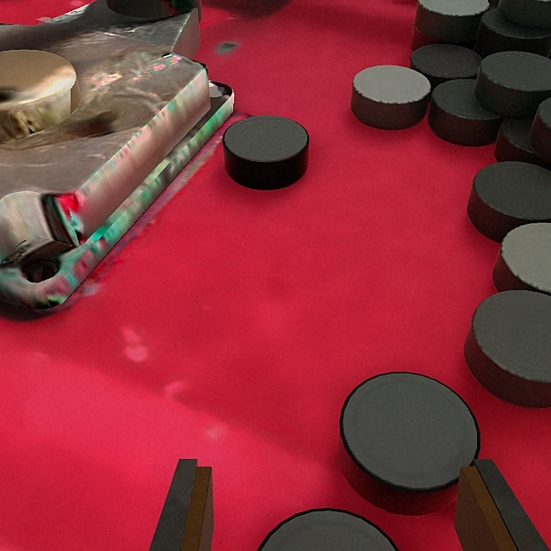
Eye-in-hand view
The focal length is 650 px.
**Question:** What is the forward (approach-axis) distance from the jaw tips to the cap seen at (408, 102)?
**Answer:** approx. 174 mm

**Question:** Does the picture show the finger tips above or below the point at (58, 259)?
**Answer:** below

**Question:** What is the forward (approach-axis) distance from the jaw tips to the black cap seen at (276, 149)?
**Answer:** approx. 143 mm

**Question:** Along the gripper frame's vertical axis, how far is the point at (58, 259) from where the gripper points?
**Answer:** up 22 mm

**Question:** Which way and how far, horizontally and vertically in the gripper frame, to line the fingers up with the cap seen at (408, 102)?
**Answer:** right 45 mm, then up 67 mm

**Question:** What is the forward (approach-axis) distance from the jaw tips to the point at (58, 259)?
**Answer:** approx. 92 mm

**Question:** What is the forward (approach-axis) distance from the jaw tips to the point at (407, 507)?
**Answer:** approx. 18 mm

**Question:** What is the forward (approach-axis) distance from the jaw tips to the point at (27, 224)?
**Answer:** approx. 98 mm

